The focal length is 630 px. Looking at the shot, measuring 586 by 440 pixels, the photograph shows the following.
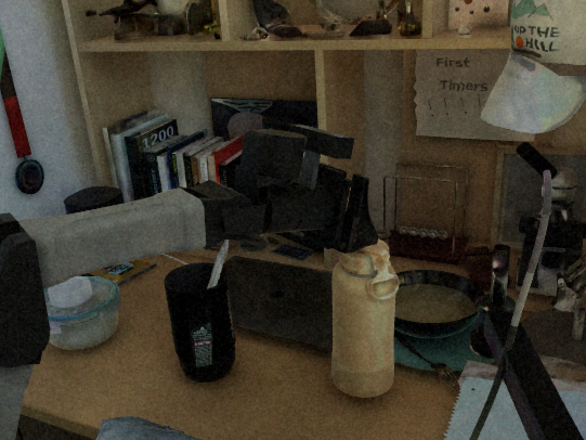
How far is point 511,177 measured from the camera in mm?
1326

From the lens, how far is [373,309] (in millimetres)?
878

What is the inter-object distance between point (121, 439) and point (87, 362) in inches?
17.41

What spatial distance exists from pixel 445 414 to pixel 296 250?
584 mm

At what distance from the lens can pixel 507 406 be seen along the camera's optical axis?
35.62 inches

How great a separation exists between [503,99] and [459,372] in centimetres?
44.3

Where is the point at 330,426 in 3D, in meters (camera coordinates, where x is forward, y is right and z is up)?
(0.929, 0.056, -0.306)

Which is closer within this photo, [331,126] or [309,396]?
[309,396]

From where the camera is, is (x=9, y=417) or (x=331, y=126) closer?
(x=9, y=417)

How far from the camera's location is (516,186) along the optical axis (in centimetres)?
133.1

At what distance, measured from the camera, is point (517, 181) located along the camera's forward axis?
132.6 centimetres

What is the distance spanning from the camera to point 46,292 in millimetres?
1191

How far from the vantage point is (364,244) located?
2.806 ft

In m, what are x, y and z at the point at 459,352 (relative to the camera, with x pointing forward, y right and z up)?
(1.073, 0.282, -0.225)

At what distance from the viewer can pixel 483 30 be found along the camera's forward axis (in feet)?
3.681

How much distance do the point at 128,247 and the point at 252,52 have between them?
951 mm

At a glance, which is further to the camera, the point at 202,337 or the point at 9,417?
the point at 202,337
